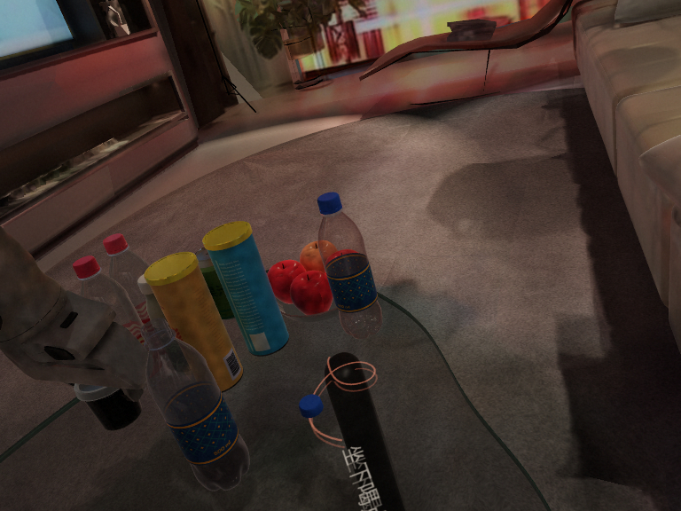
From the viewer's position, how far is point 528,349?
1230 millimetres

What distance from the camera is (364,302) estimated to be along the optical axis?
75.6 cm

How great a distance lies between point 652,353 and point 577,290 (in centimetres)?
27.7

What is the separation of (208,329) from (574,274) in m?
1.075

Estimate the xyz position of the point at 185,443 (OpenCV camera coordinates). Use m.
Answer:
(-0.164, 0.198, 0.563)

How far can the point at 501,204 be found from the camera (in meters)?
1.904

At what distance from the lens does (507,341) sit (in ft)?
4.170

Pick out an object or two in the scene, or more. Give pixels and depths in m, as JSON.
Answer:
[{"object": "clear bottle", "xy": [193, 381], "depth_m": 0.537}, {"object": "black cup", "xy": [113, 410], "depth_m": 0.659}, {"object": "red apple", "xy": [310, 286], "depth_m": 0.826}, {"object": "chips can", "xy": [251, 291], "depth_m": 0.766}, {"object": "blue bottle cap", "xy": [309, 407], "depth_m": 0.677}]

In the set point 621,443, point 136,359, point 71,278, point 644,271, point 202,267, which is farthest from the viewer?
point 71,278

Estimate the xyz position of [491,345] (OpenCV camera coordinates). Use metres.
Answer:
(0.361, 0.215, 1.272)

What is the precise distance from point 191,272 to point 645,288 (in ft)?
3.697

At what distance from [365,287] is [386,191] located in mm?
1587

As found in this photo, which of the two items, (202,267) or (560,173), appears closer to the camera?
(202,267)

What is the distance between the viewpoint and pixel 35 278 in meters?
0.559

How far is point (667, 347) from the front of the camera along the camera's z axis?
3.695 ft

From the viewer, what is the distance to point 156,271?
2.296ft

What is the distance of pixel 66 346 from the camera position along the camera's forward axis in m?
0.545

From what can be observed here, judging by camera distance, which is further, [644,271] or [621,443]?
[644,271]
